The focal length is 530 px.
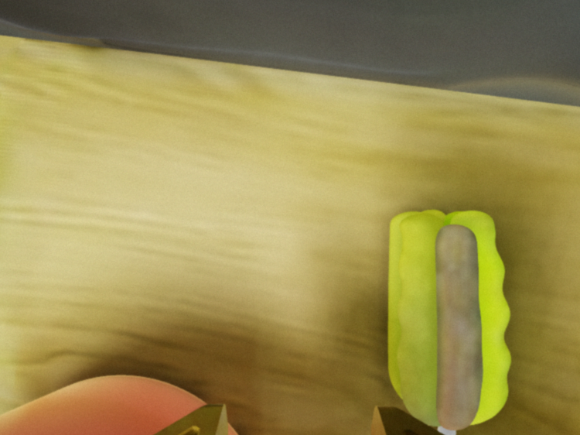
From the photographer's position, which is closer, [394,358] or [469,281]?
[469,281]

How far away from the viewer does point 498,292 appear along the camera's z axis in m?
0.241

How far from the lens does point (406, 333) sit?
0.784 feet

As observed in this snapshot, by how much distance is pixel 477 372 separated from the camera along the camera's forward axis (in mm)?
228

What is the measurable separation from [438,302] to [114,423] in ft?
0.474

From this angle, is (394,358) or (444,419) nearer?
(444,419)

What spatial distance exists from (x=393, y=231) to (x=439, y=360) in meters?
0.063

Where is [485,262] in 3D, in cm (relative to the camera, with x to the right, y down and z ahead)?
(8.9, 2.1, 24.0)

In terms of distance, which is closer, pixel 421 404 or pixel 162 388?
pixel 421 404

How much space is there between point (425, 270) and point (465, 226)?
0.030 metres

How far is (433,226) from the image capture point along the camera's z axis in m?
0.235

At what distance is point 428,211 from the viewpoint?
264 mm

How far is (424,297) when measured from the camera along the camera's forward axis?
0.233 m

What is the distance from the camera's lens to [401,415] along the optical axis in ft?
0.360

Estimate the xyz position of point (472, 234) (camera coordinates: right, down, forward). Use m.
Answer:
(0.080, 0.007, 0.233)

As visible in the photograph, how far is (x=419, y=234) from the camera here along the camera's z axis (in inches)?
9.17

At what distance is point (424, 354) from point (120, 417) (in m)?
0.132

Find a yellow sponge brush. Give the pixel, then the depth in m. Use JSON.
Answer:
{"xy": [460, 351], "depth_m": 0.227}
